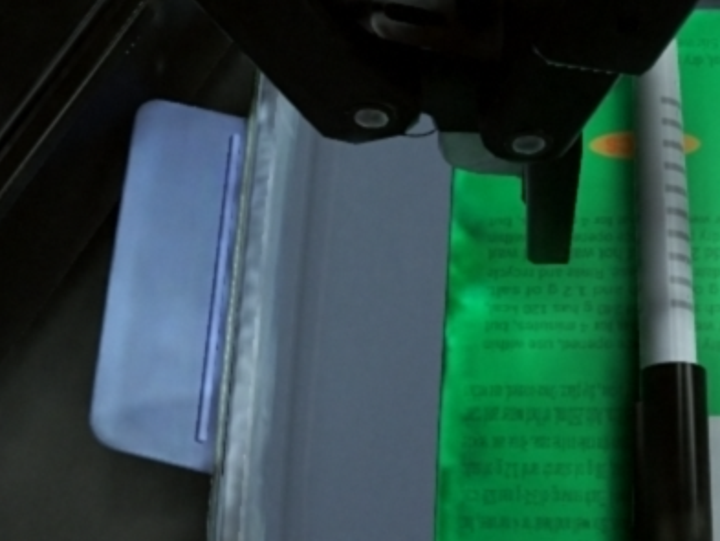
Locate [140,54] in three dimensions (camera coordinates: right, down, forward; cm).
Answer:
(-4.4, -4.4, 21.8)

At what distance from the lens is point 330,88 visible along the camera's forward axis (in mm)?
115

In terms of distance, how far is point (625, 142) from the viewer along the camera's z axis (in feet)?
0.695

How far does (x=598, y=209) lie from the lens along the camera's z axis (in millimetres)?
207

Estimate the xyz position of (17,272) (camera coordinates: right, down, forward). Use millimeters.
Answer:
(-68, 1, 216)

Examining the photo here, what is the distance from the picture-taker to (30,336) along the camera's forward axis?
0.241 metres

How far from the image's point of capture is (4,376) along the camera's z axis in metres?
0.238

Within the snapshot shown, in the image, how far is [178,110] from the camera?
0.760ft

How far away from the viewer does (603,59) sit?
99 millimetres

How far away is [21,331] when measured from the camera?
0.229 metres
